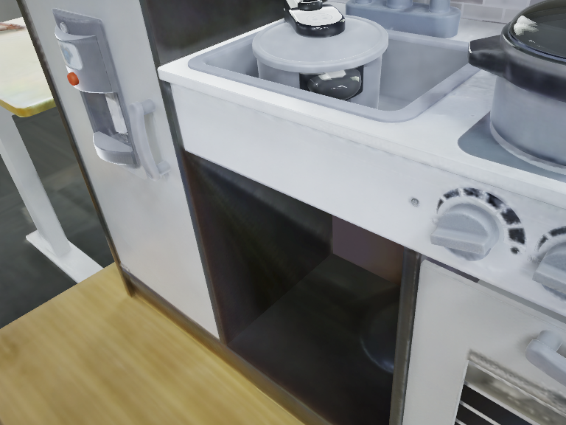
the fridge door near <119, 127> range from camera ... 657 millimetres
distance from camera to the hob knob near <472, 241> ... 324 millimetres
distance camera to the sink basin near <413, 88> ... 518 millimetres
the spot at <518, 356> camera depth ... 381 millimetres
